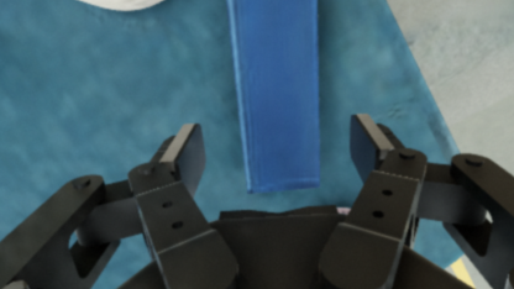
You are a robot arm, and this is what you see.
Say whether the arm needs to shift left or right to align with the spot at pixel [350, 0]. Right.
How much more must the gripper move forward for its fingers to be level with the spot at pixel [350, 0]? Measure in centimeters. 10.6 centimeters.
